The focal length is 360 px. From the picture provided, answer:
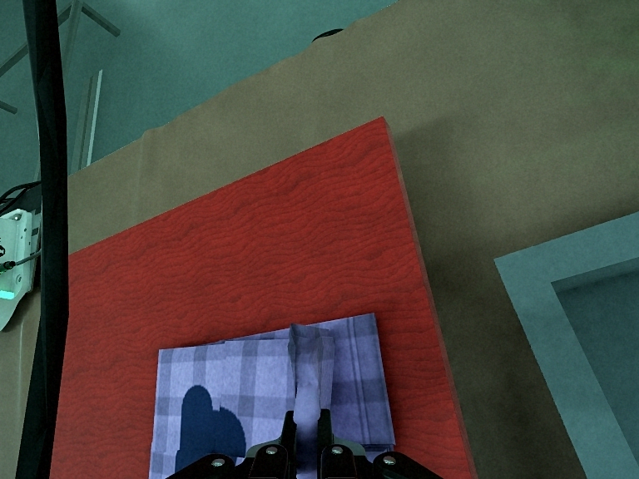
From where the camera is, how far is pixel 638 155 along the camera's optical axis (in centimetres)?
25.9

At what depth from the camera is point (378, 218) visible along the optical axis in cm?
26.1

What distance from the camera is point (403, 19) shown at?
385mm

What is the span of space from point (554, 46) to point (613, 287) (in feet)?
0.67

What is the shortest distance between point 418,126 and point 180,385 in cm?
31.1

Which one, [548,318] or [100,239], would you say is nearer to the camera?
[548,318]

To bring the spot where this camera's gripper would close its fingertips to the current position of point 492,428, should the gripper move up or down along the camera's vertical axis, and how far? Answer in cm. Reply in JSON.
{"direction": "down", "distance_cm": 4.4}

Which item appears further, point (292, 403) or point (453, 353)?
point (453, 353)

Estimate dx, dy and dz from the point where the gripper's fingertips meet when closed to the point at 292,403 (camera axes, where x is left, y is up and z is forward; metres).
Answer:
(0.012, -0.015, 0.061)

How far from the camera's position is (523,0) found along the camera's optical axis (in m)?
0.33

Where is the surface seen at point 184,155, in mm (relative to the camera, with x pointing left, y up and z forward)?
(191, 118, 508)

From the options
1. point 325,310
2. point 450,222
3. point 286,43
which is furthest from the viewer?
point 286,43

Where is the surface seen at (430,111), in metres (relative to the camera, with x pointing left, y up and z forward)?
(-0.106, 0.122, 0.344)

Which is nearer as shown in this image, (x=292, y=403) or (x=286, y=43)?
(x=292, y=403)

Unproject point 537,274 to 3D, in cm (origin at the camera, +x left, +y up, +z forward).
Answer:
(-12.2, -1.9, 20.2)

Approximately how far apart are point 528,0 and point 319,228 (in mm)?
283

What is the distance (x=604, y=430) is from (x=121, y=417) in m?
0.37

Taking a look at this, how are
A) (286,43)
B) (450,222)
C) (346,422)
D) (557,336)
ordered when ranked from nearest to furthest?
(557,336) → (346,422) → (450,222) → (286,43)

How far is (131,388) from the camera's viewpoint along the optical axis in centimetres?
34.0

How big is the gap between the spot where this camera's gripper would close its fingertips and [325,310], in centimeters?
9.6

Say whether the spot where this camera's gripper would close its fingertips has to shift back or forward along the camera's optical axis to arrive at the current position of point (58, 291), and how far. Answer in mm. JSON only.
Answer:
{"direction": "back", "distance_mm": 96}

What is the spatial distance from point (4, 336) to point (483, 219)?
783 millimetres

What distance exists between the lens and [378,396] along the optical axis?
0.22 m

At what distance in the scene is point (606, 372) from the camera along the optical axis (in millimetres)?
235

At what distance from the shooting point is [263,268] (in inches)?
11.80

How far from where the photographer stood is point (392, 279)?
0.805 feet
